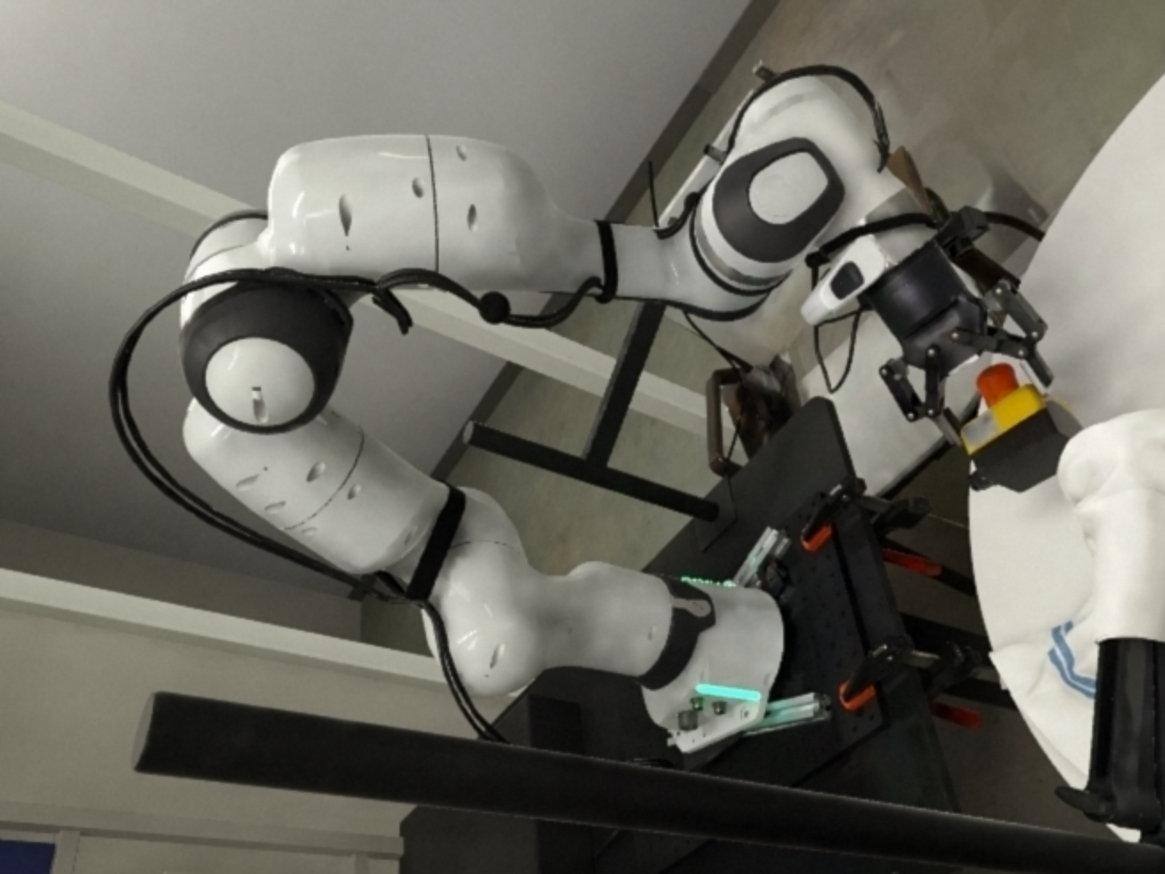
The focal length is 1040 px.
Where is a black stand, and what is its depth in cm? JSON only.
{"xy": [958, 841], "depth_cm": 54.0}
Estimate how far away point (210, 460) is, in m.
0.807
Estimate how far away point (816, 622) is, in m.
1.149
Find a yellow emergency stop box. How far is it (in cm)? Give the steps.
Pixel: (1032, 450)
Edge pixels: (976, 491), (1037, 391)
Size in the image = sqrt((1037 - 976)**2 + (491 - 391)**2) = 117 px
Real size ~ 10.9 cm
Distance from the camera = focal length * real size / size in the image = 1040 * 10.9 / 117 = 96.9 cm
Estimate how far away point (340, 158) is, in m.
0.716
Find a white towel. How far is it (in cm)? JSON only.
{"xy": [1164, 459], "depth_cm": 67.8}
